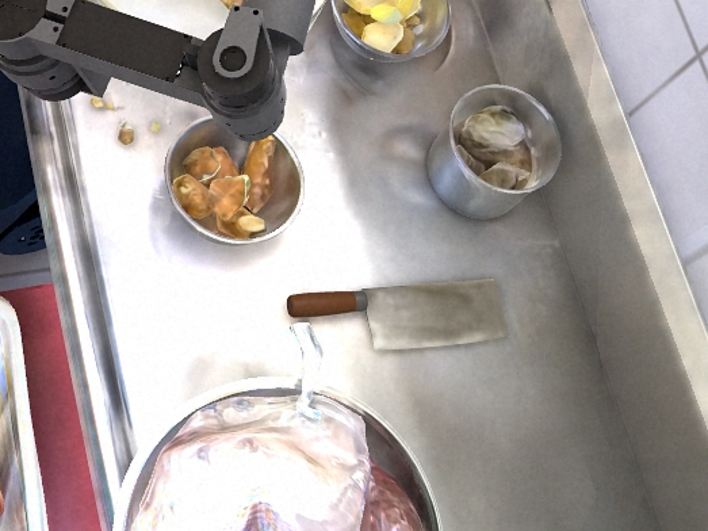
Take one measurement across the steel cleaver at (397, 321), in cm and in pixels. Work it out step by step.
Real size ≈ 8.3 cm
Edge pixels: (395, 285), (400, 349)
Size in the image = √((400 - 395)² + (349 - 285)²) = 64 px
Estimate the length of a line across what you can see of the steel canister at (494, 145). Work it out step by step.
Real size ≈ 17.9 cm
Edge pixels: (435, 189), (545, 109)
Size in the image = √((545 - 435)² + (189 - 109)²) = 136 px
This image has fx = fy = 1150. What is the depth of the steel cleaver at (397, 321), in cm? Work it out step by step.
Distance from the camera = focal length × real size / size in the image = 1150 × 8.3 / 64 = 149.1 cm
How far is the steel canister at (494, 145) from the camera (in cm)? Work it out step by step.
Distance from the camera = focal length × real size / size in the image = 1150 × 17.9 / 136 = 151.4 cm
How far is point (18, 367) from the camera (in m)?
1.450
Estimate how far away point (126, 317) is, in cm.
137.7
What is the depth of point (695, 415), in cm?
135.3
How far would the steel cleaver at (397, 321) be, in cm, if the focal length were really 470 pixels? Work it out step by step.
Distance from the camera = focal length × real size / size in the image = 470 × 8.3 / 64 = 61.0 cm
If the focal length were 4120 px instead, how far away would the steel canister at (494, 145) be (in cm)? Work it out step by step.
Distance from the camera = focal length × real size / size in the image = 4120 × 17.9 / 136 = 542.3 cm
